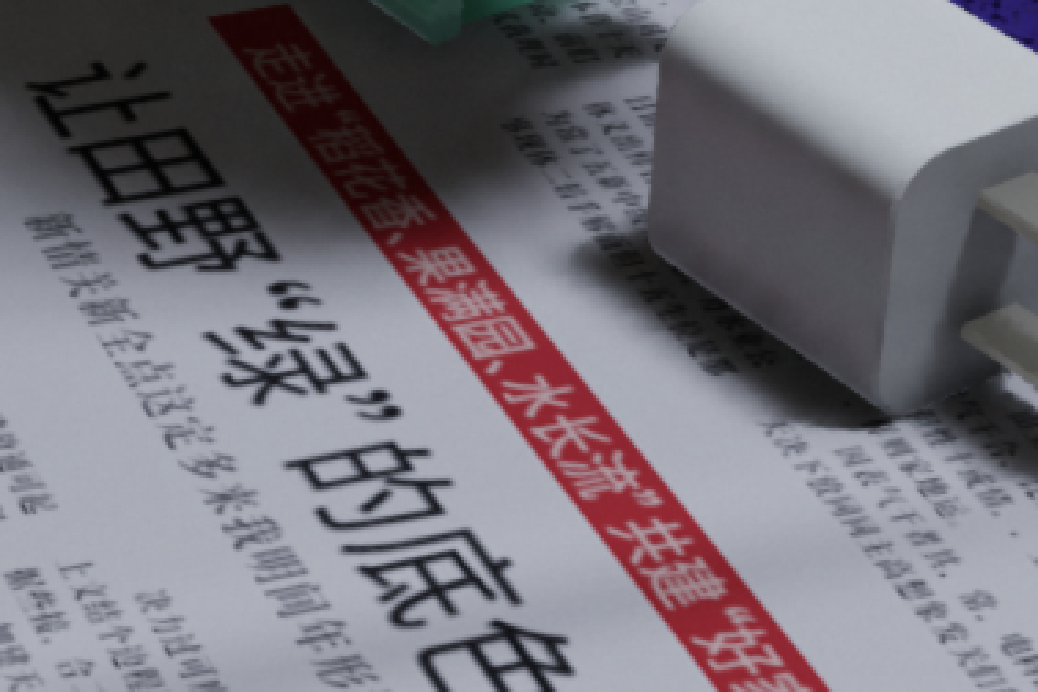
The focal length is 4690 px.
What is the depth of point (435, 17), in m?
0.432
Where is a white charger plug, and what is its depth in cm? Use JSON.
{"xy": [819, 122], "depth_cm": 37.8}
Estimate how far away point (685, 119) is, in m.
0.390
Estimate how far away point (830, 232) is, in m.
0.379
